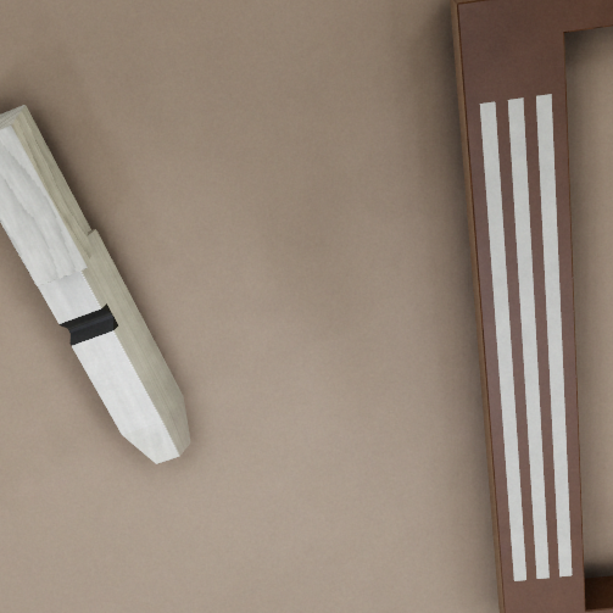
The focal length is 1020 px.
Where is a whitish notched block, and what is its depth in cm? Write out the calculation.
Pixel: (79, 260)
Edges: (48, 306), (116, 268)
Apparent span = √((116 − 48)² + (306 − 268)²) = 78 px
True span ≈ 1.7 cm
Depth = focal length × true span ÷ apparent span = 1020 × 1.7 ÷ 78 = 22.2 cm
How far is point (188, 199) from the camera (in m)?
0.223
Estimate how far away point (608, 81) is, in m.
0.214
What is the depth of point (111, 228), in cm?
22.6
